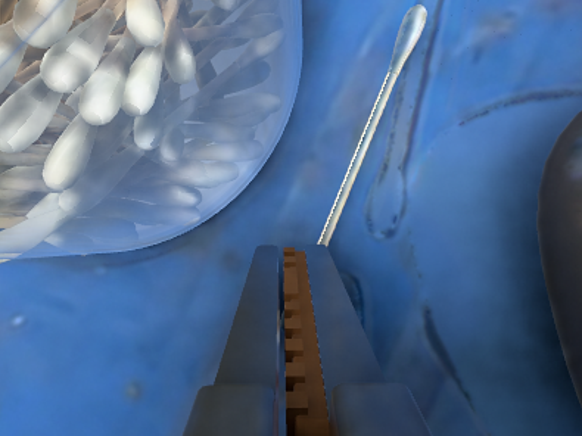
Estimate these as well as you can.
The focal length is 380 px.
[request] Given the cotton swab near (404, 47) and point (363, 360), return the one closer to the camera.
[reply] Point (363, 360)
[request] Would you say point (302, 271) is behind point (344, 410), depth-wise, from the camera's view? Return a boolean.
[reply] True
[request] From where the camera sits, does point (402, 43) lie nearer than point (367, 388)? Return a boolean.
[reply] False
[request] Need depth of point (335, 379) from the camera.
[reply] 39 millimeters
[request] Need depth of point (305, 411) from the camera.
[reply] 35 millimeters
